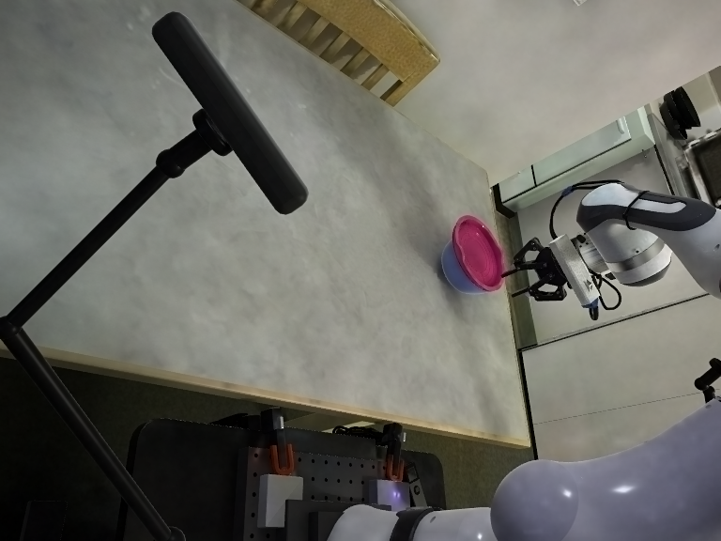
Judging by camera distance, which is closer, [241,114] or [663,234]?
[241,114]

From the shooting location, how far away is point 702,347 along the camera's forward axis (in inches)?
88.66

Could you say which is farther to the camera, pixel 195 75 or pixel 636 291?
pixel 636 291

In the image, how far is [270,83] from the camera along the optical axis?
1072 mm

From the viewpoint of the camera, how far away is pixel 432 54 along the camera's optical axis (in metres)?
1.292

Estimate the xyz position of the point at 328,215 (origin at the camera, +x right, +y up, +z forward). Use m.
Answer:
(-0.061, 0.103, 1.053)

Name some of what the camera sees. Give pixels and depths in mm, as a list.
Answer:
- wooden chair (406,49): 1281 mm
- blue bowl (453,270): 1199 mm
- pink plate (475,242): 1249 mm

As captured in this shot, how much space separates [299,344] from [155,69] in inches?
19.36

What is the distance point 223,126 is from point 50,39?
20.23 inches

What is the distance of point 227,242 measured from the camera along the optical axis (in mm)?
867

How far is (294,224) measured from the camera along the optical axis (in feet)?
3.222

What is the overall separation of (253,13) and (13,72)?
1.701 ft

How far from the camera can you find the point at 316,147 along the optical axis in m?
1.100

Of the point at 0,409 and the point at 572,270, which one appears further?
the point at 0,409

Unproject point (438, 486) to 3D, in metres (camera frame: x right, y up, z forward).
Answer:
(0.145, -0.399, 1.041)

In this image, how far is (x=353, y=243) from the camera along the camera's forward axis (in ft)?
3.528

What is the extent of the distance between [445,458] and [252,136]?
6.538 ft

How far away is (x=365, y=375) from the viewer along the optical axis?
3.198ft
